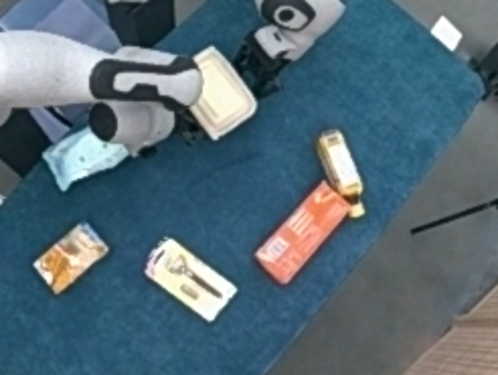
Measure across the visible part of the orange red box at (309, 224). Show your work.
Physical size ≈ 23.4 cm
Edge pixels: (267, 271), (337, 194)
Apparent size = √((337 − 267)² + (271 − 194)²) = 104 px
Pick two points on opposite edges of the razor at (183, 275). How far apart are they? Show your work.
Physical size ≈ 19.6 cm
Edge pixels: (151, 251), (222, 305)
Apparent size = √((222 − 151)² + (305 − 251)²) = 89 px
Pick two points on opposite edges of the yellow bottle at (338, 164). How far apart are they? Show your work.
Physical size ≈ 17.9 cm
Edge pixels: (326, 132), (354, 205)
Apparent size = √((354 − 326)² + (205 − 132)²) = 78 px
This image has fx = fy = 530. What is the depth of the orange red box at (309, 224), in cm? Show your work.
Depth = focal length × physical size ÷ apparent size = 530 × 23.4 ÷ 104 = 119.2 cm
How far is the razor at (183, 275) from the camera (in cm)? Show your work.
Depth = focal length × physical size ÷ apparent size = 530 × 19.6 ÷ 89 = 116.7 cm
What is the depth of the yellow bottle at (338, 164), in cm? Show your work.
Depth = focal length × physical size ÷ apparent size = 530 × 17.9 ÷ 78 = 121.6 cm
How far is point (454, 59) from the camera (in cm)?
131.2
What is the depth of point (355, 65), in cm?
128.4
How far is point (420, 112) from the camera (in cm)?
127.5
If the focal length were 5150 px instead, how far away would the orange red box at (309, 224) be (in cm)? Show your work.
Depth = focal length × physical size ÷ apparent size = 5150 × 23.4 ÷ 104 = 1158.7 cm
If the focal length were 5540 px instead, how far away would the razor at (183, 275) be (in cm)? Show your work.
Depth = focal length × physical size ÷ apparent size = 5540 × 19.6 ÷ 89 = 1220.0 cm
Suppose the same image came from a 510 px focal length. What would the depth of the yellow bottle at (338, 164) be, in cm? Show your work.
Depth = focal length × physical size ÷ apparent size = 510 × 17.9 ÷ 78 = 117.0 cm
